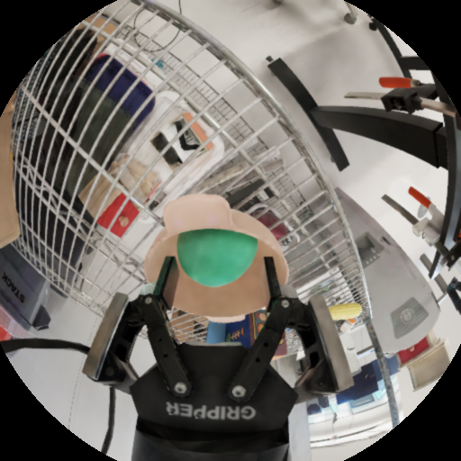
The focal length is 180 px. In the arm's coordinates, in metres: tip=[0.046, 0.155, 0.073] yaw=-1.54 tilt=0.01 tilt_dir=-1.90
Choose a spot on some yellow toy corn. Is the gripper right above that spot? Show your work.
Yellow toy corn: pixel (352, 307)
Where the gripper would land: (220, 236)
Offset right in the picture: about 0.246 m
Offset up in the picture: about -0.170 m
Picture right, in the arm's axes = (cos(yaw), sin(yaw)) = (cos(-1.54), sin(-1.54)) = (0.031, -1.000)
Picture up, in the arm's axes = (-sin(yaw), cos(yaw)) = (1.000, 0.031)
Move = offset right * picture right + offset up * picture up = 0.246 * (0.031, -1.000) + (-0.170) * (1.000, 0.031) = (-0.162, -0.251) m
New position = tip + move = (0.046, 0.155) + (-0.162, -0.251) = (-0.116, -0.096) m
Distance to move = sqrt((-0.162)^2 + (-0.251)^2) = 0.299 m
Lined up (within 0.02 m)? 0.299 >= 0.02, so no
